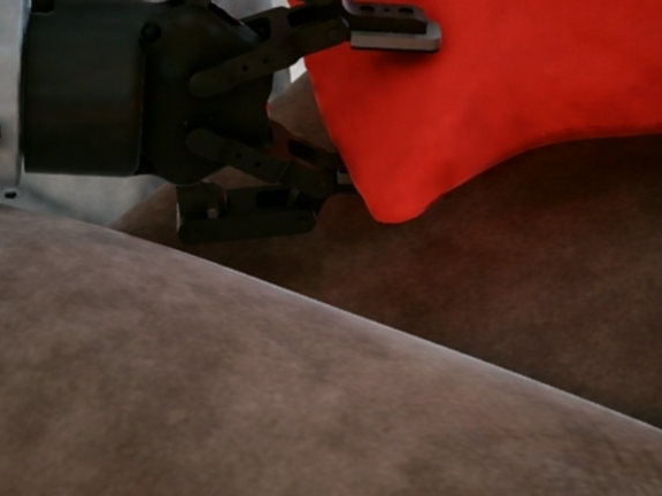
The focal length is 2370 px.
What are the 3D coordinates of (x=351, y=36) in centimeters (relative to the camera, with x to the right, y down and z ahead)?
(0.8, -8.7, 97.7)

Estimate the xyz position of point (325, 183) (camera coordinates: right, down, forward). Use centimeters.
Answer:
(-0.2, -2.8, 100.7)

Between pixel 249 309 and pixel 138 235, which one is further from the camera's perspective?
pixel 138 235

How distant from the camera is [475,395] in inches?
33.36

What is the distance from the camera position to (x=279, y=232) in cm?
101.8

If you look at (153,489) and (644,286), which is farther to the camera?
(644,286)

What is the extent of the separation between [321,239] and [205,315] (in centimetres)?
19.1

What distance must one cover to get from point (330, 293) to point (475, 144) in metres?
0.101

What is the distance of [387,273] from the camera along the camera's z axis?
3.397ft

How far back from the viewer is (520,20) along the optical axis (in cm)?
99.1

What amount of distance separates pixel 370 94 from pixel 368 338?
0.481 feet

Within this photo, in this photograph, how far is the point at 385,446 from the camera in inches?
31.74

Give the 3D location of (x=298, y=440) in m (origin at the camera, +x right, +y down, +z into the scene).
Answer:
(-0.011, 0.066, 0.807)

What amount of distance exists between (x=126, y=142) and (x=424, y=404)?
199 mm

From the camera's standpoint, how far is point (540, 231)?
3.437 ft

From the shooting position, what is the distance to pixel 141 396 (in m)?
0.824

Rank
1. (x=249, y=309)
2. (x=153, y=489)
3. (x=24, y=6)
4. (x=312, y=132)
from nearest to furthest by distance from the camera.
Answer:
1. (x=153, y=489)
2. (x=249, y=309)
3. (x=24, y=6)
4. (x=312, y=132)

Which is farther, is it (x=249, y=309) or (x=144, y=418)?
(x=249, y=309)

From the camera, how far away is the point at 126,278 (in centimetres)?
89.1

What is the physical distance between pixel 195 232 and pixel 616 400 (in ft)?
0.632

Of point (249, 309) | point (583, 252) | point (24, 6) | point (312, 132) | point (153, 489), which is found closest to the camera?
point (153, 489)

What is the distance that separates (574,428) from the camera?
32.86 inches

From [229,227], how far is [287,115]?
0.514ft
